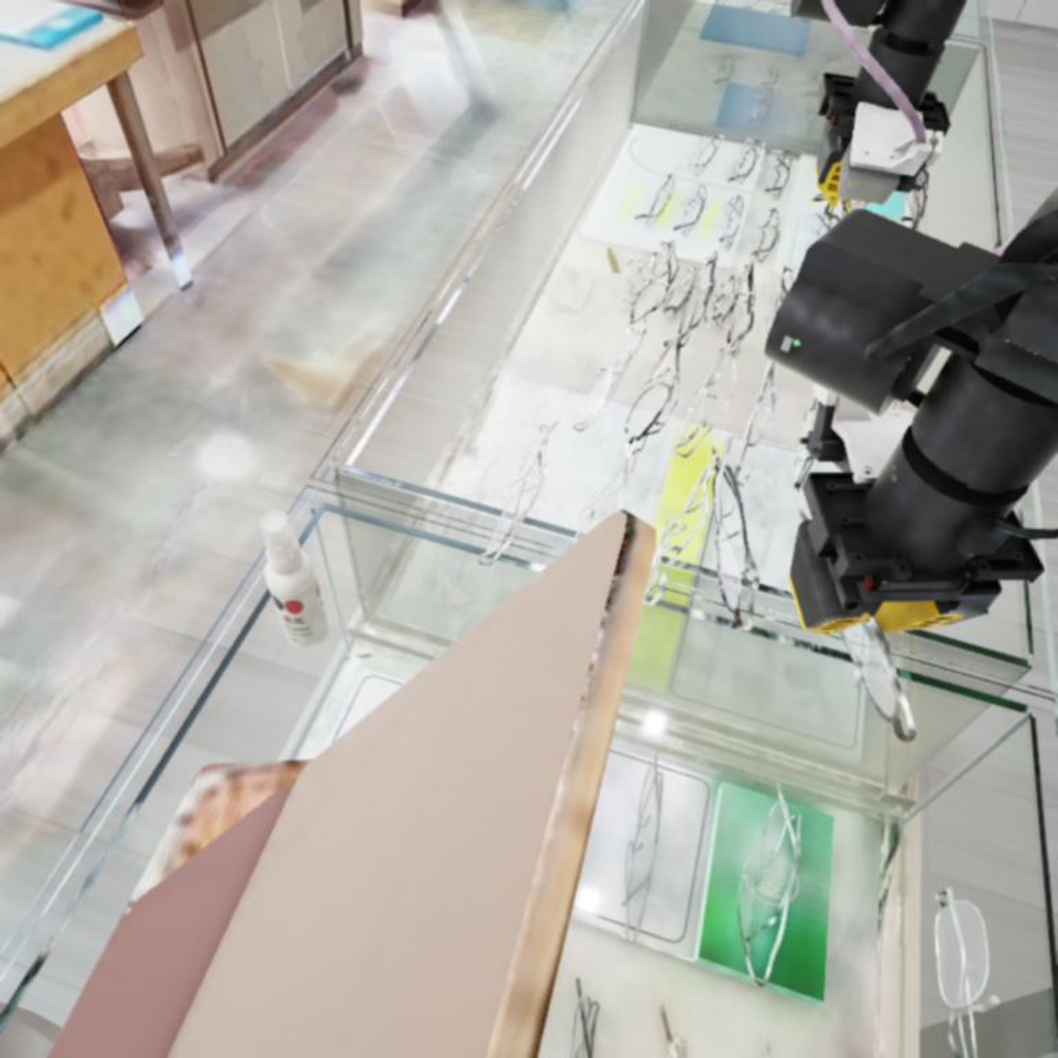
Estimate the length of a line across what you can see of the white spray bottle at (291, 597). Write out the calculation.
True span ≈ 2.9 cm
Edges: (274, 603), (320, 588)
Span in pixels = √((320 − 274)² + (603 − 588)²) = 48 px
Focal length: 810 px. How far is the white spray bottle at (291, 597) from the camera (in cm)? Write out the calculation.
Distance from the camera = focal length × true span / span in pixels = 810 × 2.9 / 48 = 48.9 cm
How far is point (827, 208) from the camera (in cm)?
87.5
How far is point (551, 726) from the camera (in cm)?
21.4
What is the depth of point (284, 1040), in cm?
26.1
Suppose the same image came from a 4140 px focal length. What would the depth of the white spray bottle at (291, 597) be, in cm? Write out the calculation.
Distance from the camera = focal length × true span / span in pixels = 4140 × 2.9 / 48 = 250.1 cm
